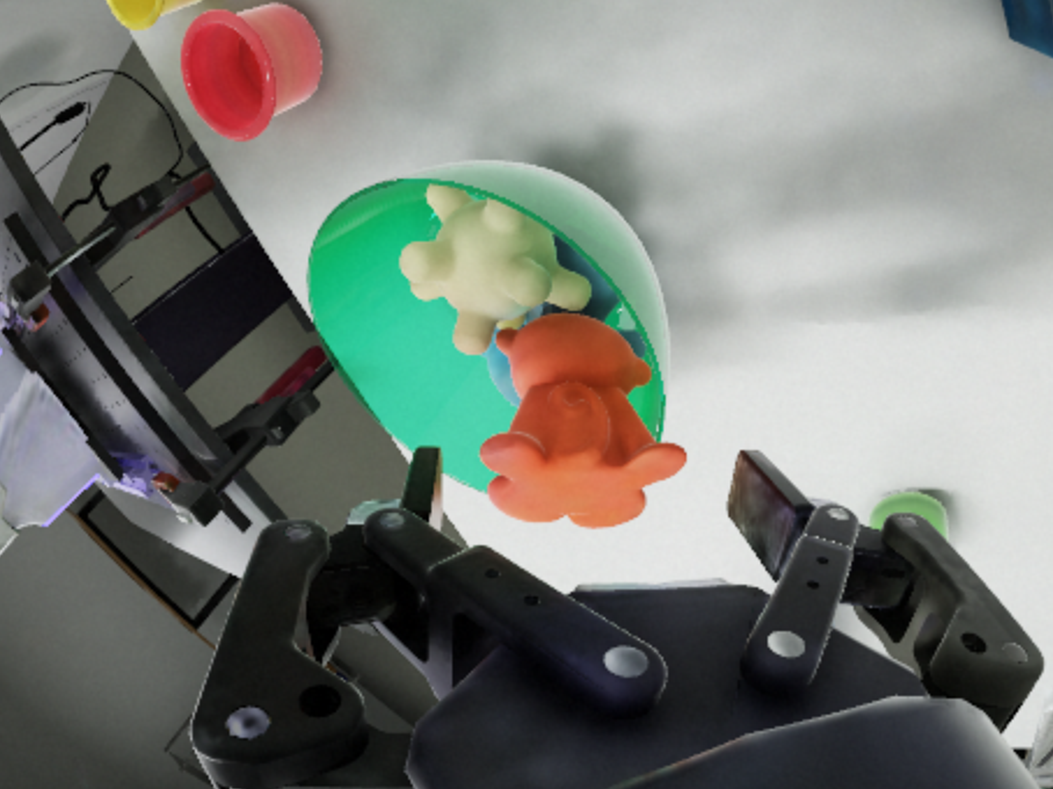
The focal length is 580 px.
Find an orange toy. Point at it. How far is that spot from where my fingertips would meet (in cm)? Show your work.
Where the fingertips would meet: pixel (585, 458), depth ≈ 17.0 cm
Orange toy: pixel (578, 360), depth ≈ 19.9 cm
Forward = object depth - fingertip depth = 19.9 - 17.0 = 2.9 cm
Right of the fingertips ≈ 0.4 cm
Down from the fingertips ≈ -3.2 cm
Total distance = sqrt(forward^2 + right^2 + down^2) = sqrt(2.9^2 + 0.4^2 + (-3.2)^2) = 4.3 cm
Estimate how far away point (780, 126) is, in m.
0.17
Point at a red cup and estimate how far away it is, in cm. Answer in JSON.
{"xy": [272, 52], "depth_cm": 21.2}
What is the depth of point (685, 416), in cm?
28.1
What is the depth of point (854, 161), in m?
0.16
